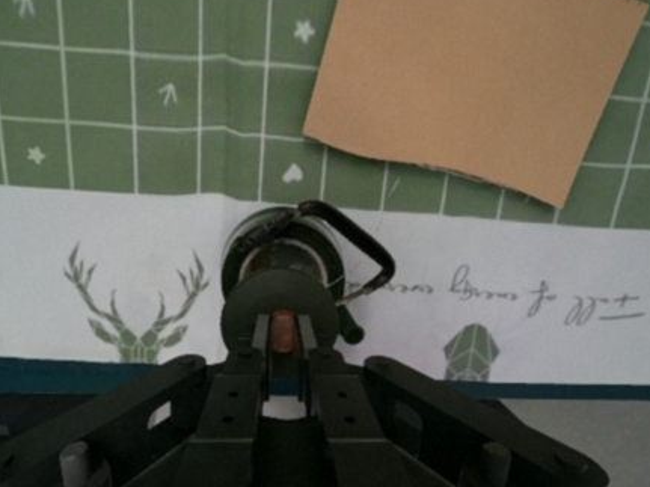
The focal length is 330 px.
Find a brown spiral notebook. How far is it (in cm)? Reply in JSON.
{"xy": [400, 97], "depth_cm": 22.9}
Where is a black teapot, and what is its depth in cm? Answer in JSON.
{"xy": [246, 245], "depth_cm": 18.8}
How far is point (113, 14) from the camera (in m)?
0.224
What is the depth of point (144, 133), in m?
0.241
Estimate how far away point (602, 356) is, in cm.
28.9
